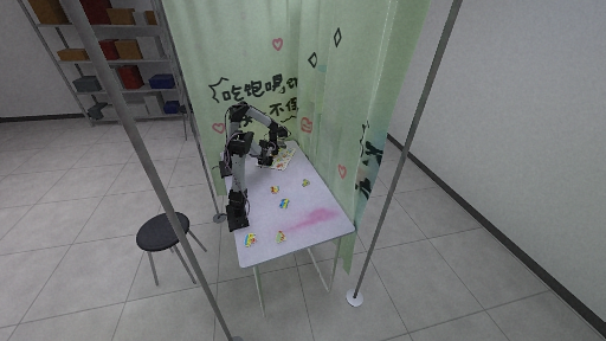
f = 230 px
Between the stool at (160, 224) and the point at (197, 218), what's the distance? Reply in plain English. The actual distance between the stool at (160, 224) and the point at (197, 218) is close to 2.2 ft.
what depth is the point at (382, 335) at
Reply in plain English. In this image, the depth of the point at (382, 335) is roughly 4.7 ft.
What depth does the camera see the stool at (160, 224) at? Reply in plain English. The camera is separated from the stool at (160, 224) by 4.9 ft.
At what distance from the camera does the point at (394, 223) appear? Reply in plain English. The point at (394, 223) sits 7.1 ft from the camera.
